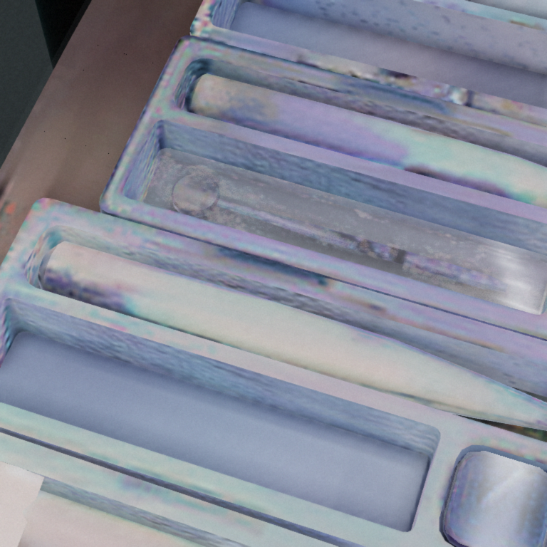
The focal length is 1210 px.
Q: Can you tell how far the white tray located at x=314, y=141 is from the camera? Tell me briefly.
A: The white tray located at x=314, y=141 sits about 0.563m away.
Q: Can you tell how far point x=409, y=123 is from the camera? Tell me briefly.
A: Point x=409, y=123 sits about 0.573m away.
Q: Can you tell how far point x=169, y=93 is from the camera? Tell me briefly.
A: Point x=169, y=93 sits about 0.572m away.
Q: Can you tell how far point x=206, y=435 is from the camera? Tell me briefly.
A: Point x=206, y=435 sits about 0.517m away.
